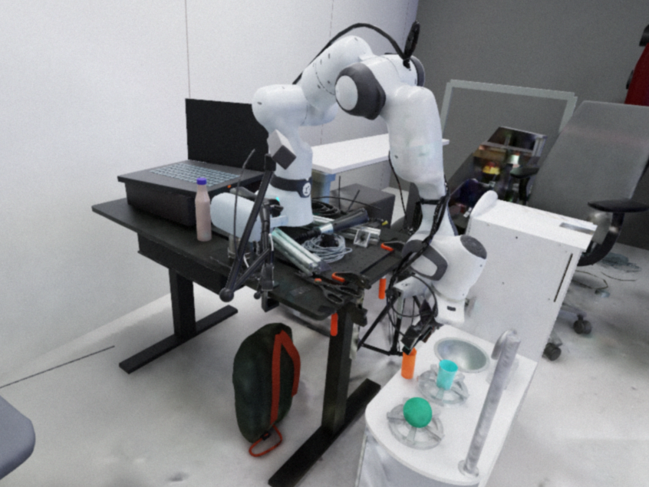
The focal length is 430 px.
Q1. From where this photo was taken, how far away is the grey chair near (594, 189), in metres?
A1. 2.10

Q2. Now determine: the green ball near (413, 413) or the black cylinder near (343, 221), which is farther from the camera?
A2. black cylinder

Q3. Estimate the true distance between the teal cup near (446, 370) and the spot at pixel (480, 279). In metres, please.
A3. 0.33

